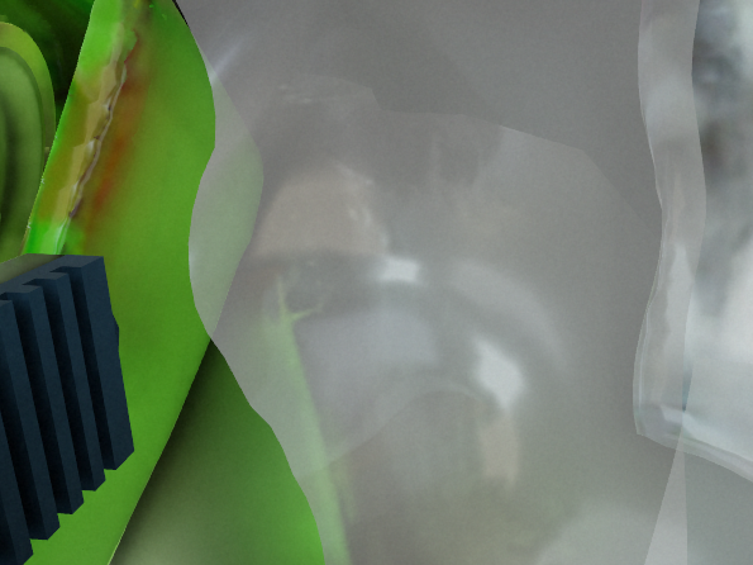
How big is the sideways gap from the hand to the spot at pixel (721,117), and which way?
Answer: Right by 0.056 metres.
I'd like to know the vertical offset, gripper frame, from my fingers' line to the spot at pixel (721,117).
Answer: Up by 0.017 metres.
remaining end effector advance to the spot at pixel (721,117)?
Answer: 0.134 metres.
